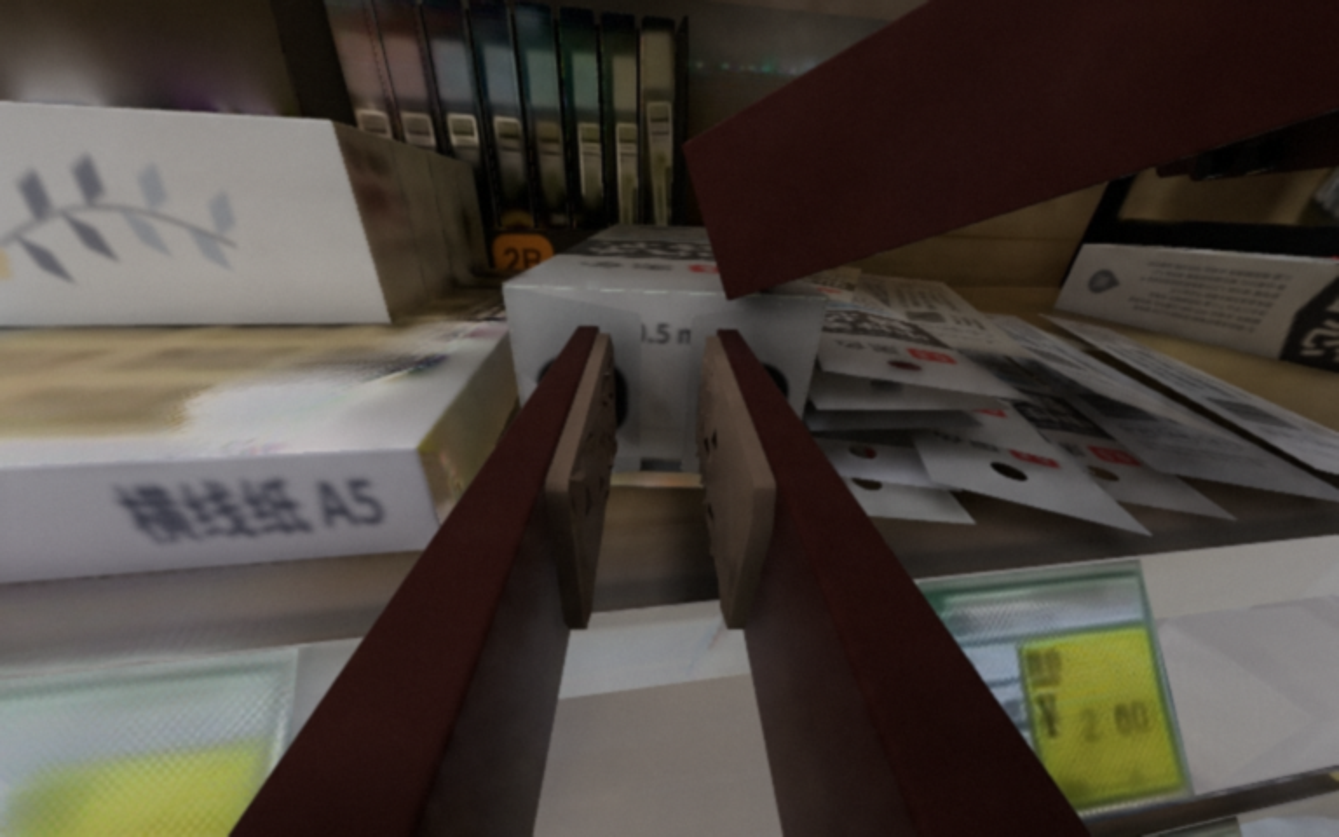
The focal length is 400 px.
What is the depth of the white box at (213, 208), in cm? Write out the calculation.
Real size ~ 5.4 cm
Edge pixels: (213, 113), (213, 323)
Size in the image = 323 - 113 = 210 px
Distance = focal length * real size / size in the image = 400 * 5.4 / 210 = 10.3 cm
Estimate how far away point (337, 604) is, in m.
0.06
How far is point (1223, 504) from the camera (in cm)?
9.1
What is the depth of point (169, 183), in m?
0.10
